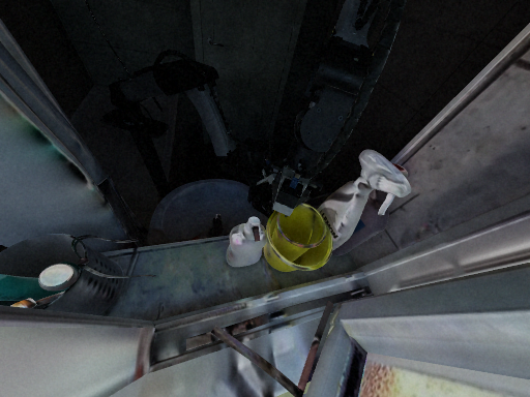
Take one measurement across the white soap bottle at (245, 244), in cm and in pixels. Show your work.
Real size: about 6.7 cm
Opposite edges: (230, 244), (263, 246)
Size in the image = sqrt((263 - 230)^2 + (246 - 244)^2) = 33 px
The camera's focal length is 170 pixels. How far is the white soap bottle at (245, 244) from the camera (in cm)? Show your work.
Depth = focal length * real size / size in the image = 170 * 6.7 / 33 = 34.5 cm
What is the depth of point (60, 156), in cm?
21.8
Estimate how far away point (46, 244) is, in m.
0.278
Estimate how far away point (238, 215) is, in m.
0.848
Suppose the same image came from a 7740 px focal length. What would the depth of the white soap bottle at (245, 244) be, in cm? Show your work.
Depth = focal length * real size / size in the image = 7740 * 6.7 / 33 = 1571.5 cm
